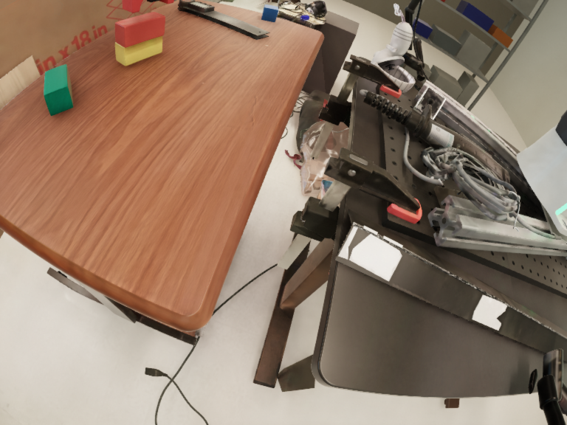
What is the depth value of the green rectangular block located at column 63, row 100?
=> 8.2 inches
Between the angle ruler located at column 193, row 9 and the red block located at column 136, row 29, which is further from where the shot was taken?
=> the angle ruler
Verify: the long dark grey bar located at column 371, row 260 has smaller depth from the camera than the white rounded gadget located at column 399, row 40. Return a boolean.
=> true
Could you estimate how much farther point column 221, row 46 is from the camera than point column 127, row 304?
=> 7.9 inches
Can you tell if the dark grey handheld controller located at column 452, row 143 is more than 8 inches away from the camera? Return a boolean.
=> true
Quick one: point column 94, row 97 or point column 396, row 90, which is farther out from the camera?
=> point column 396, row 90
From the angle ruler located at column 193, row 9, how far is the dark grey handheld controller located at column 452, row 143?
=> 19.7 inches
